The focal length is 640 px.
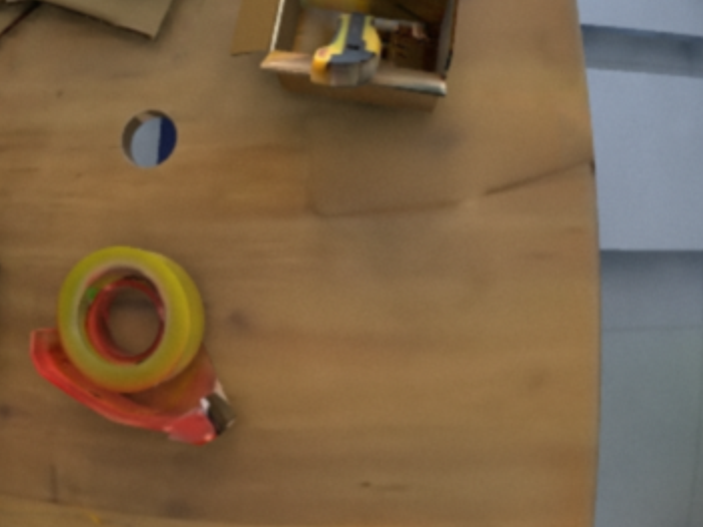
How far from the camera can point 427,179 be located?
51.7cm

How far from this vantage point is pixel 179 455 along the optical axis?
50.9 cm

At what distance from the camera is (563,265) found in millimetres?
513

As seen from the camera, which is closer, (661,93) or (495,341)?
(495,341)

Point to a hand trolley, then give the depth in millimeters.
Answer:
(689, 195), 1169 millimeters

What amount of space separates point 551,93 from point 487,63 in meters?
0.062

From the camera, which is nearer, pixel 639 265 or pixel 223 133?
pixel 223 133

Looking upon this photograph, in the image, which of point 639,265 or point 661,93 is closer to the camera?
point 661,93

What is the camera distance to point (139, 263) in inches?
18.46

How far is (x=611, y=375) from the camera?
128.8 centimetres

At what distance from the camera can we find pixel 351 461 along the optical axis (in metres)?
0.507

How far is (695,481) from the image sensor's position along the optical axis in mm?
1272

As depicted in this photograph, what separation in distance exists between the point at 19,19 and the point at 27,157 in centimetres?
13.8

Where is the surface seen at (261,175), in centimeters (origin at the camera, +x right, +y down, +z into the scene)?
(-7.4, -7.2, 51.9)

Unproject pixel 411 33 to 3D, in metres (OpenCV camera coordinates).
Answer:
(0.052, -0.195, 0.518)

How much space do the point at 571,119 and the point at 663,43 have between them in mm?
1046

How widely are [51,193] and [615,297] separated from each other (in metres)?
1.146

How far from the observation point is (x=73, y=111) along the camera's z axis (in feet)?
1.719
